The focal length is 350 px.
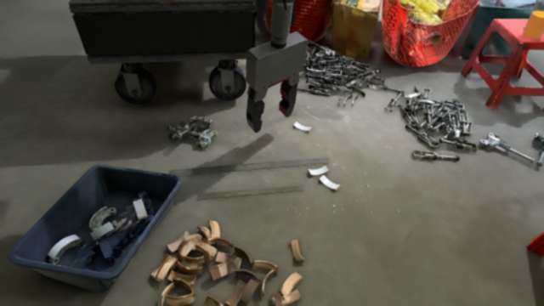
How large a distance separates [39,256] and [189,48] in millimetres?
689

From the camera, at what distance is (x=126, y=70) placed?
1189 mm

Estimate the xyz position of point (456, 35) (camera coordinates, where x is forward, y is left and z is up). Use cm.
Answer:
(154.7, -80.9, 51.7)

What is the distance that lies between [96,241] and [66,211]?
111 millimetres

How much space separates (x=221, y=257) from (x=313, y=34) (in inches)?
47.26

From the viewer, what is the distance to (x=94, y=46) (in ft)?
3.455

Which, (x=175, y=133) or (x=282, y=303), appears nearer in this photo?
(x=282, y=303)

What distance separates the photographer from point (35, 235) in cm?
80.1

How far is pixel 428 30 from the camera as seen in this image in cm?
147.3

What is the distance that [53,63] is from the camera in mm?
1520

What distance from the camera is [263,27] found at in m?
1.458

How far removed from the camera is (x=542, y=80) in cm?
138.7

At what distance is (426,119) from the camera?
1.287 meters

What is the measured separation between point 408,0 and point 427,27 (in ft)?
0.683

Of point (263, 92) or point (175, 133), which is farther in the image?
point (175, 133)

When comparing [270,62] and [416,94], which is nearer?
[270,62]

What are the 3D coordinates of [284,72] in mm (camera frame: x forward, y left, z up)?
(995, -35, 227)
